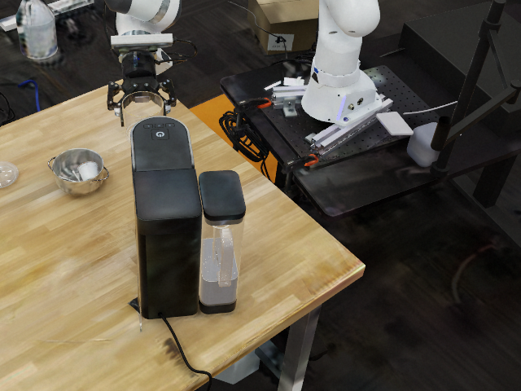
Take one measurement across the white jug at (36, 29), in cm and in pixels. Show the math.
True size ~ 16.3 cm
Edges: (18, 31), (55, 27)
Apparent size = sqrt((55 - 18)**2 + (31 - 27)**2) = 37 px
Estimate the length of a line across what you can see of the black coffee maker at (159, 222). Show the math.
True size ~ 40.5 cm
Edges: (132, 127), (186, 315)
Apparent size = sqrt((186 - 132)**2 + (315 - 127)**2) = 196 px
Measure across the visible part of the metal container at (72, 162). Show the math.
True size ~ 12.3 cm
Edges: (56, 182), (103, 159)
Apparent size = sqrt((103 - 56)**2 + (182 - 159)**2) = 52 px
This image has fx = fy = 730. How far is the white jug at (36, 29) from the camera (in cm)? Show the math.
Distance = focal length * true size / apparent size = 730 * 16.3 / 37 = 321.6 cm
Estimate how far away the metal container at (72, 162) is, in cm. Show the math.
Distance = focal length * true size / apparent size = 730 * 12.3 / 52 = 172.7 cm
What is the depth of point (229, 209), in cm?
134.0
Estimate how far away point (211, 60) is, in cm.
346.3
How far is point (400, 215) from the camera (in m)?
2.842
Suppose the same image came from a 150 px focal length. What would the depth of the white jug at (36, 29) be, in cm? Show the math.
Distance = focal length * true size / apparent size = 150 * 16.3 / 37 = 66.1 cm
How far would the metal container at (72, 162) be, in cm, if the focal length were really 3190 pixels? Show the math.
Distance = focal length * true size / apparent size = 3190 * 12.3 / 52 = 754.6 cm
